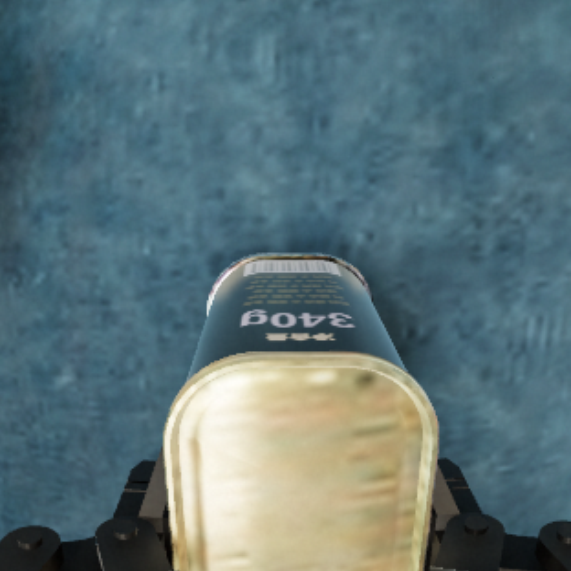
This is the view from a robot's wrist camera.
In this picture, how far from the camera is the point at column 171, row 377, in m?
0.227 metres.
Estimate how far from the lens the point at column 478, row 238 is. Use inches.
8.4 inches.
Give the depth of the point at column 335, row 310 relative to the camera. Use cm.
15.4 centimetres.
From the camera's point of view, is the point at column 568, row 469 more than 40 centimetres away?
No.
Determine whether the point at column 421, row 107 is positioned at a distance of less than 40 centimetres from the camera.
Yes.
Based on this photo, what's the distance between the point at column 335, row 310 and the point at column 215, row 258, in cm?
7.4 centimetres.
